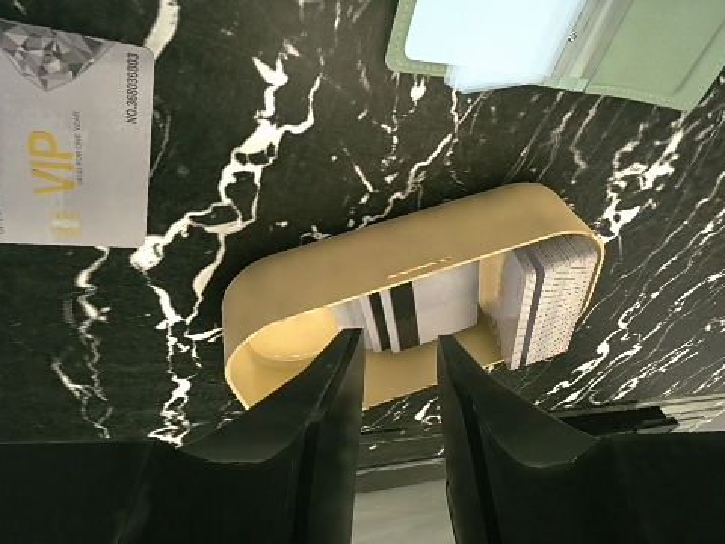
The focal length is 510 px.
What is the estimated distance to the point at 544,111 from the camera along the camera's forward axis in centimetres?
22.8

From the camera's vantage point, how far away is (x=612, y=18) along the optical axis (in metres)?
0.197

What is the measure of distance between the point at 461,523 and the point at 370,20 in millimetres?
159

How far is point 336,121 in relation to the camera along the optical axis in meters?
0.204

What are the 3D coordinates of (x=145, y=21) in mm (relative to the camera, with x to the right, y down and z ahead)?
(-66, -76, 161)

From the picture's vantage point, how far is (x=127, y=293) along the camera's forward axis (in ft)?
0.787

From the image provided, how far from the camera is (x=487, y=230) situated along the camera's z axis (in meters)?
0.229

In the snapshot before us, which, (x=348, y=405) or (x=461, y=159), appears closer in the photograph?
(x=348, y=405)

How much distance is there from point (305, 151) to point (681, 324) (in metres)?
0.406

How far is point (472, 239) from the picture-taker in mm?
226

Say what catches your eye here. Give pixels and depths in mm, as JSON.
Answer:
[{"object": "beige open box", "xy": [426, 242], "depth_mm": 229}, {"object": "vip card", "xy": [59, 159], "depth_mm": 184}]

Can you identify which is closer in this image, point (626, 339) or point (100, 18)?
point (100, 18)

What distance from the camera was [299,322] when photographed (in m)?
0.286

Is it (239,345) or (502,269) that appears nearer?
(239,345)

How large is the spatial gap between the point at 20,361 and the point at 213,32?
0.184 meters

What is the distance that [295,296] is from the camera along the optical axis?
0.219 meters

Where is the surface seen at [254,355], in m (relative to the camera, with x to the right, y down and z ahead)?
(-0.060, 0.047, 0.291)

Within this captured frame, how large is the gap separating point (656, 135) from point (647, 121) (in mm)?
14
